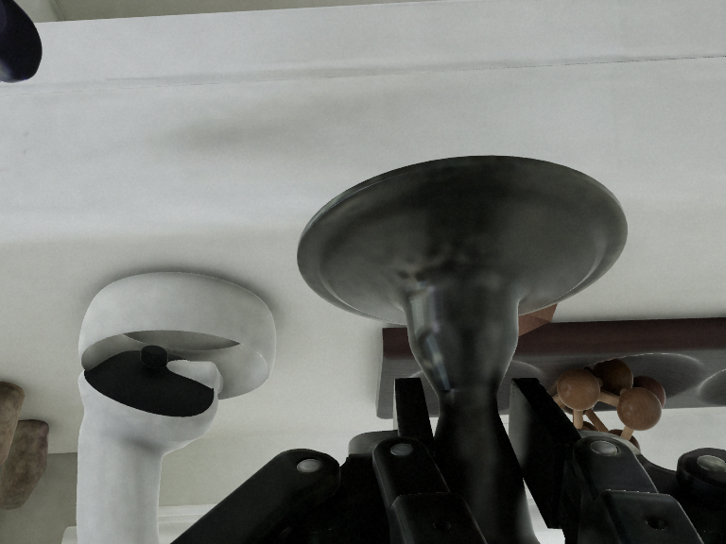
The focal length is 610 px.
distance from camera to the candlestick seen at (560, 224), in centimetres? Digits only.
15.4
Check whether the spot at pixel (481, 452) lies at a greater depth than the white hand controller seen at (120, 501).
Nope.
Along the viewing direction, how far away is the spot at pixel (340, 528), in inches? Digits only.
4.5
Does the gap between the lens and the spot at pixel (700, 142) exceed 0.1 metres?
Yep.
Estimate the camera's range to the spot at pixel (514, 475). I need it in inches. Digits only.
5.8
